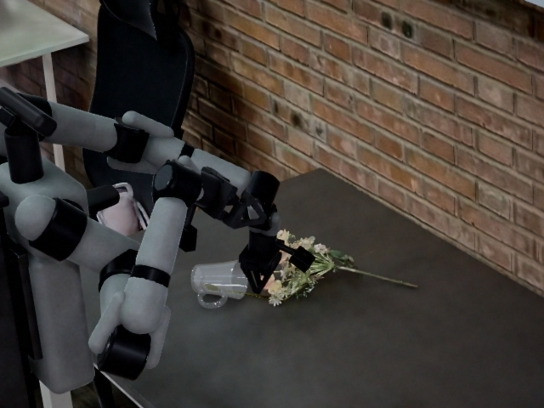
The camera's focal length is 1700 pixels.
the clear glass cup at pixel (210, 280)/the spot at pixel (122, 0) farther from lens:
the spot at pixel (122, 0)
range delta the spot at pixel (125, 109) minus the spot at pixel (274, 294):
0.93 metres
the spot at pixel (5, 171) distance from lens:
3.06 metres
